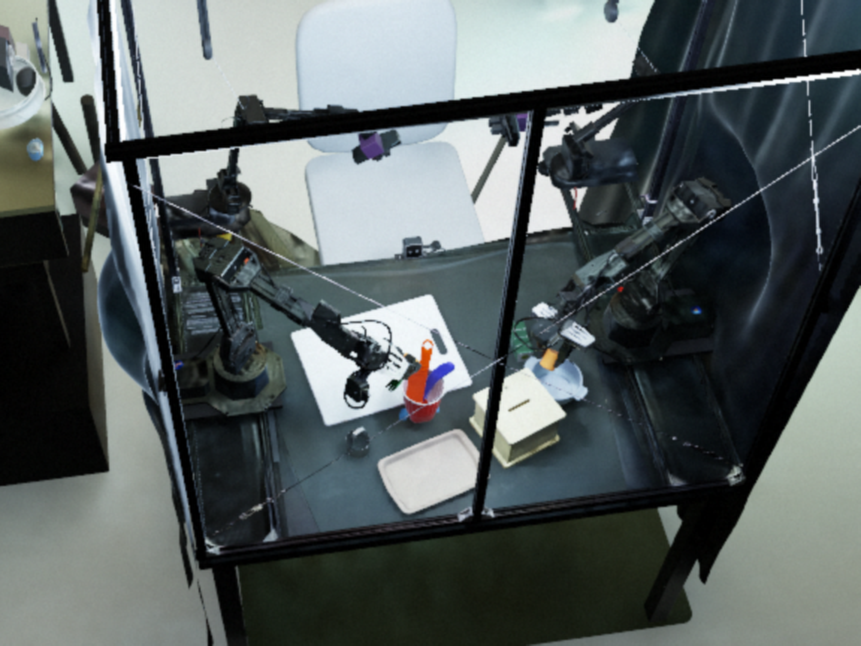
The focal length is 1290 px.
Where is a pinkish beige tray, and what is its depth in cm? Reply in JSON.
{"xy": [440, 459], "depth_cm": 291.0}
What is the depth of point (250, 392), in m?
2.969
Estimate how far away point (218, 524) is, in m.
2.844
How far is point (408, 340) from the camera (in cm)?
310.0
